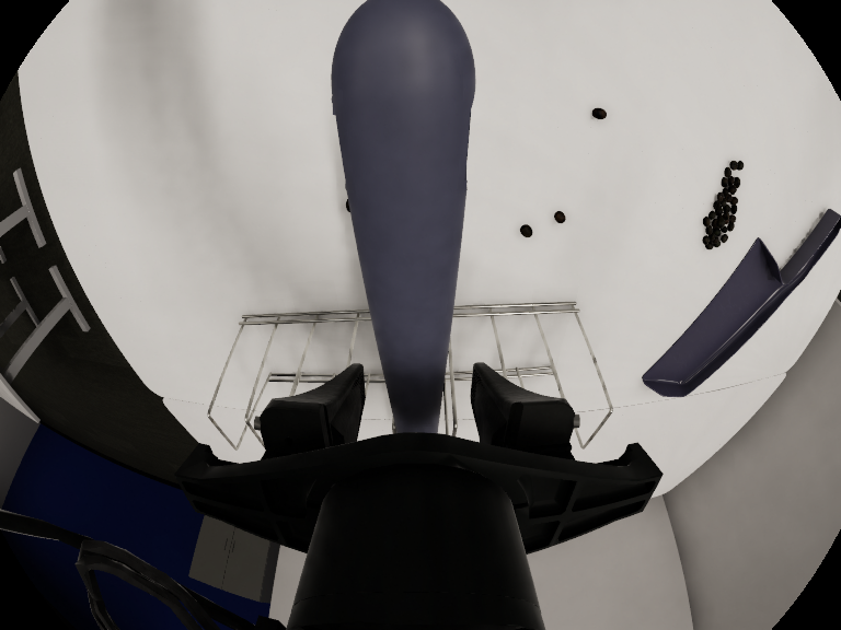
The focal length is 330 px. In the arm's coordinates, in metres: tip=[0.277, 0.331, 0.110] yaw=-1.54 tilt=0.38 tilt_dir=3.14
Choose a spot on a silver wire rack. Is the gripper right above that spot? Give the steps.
Silver wire rack: pixel (257, 378)
Spot straight below the gripper: (419, 354)
Error right in the image ≈ -0.123 m
Error up in the image ≈ -0.044 m
Image right, in the arm's axes = (cos(yaw), sin(yaw)) = (cos(-1.54), sin(-1.54)) = (0.031, -1.000)
Image up, in the arm's axes = (-sin(yaw), cos(yaw)) = (1.000, 0.031)
Move = error right · image right + error up · image up = -0.123 · (0.031, -1.000) + (-0.044) · (1.000, 0.031) = (-0.048, 0.122) m
Target = tip + move = (0.277, 0.331) + (-0.048, 0.122) = (0.229, 0.453) m
Length of the move = √((-0.048)² + 0.122²) = 0.131 m
Lined up (within 0.02 m)? 0.131 ≥ 0.02, so no
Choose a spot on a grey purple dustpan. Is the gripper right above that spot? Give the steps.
Grey purple dustpan: pixel (724, 312)
Spot straight below the gripper: (419, 354)
Error right in the image ≈ 0.349 m
Error up in the image ≈ -0.028 m (measured in the arm's xy plane; from this camera angle, the point appears above the landing spot)
Image right, in the arm's axes = (cos(yaw), sin(yaw)) = (cos(-1.54), sin(-1.54)) = (0.031, -1.000)
Image up, in the arm's axes = (-sin(yaw), cos(yaw)) = (1.000, 0.031)
Move = error right · image right + error up · image up = 0.349 · (0.031, -1.000) + (-0.028) · (1.000, 0.031) = (-0.017, -0.350) m
Target = tip + move = (0.277, 0.331) + (-0.017, -0.350) = (0.260, -0.019) m
Length of the move = √((-0.017)² + (-0.350)²) = 0.350 m
Lined up (within 0.02 m)? 0.350 ≥ 0.02, so no
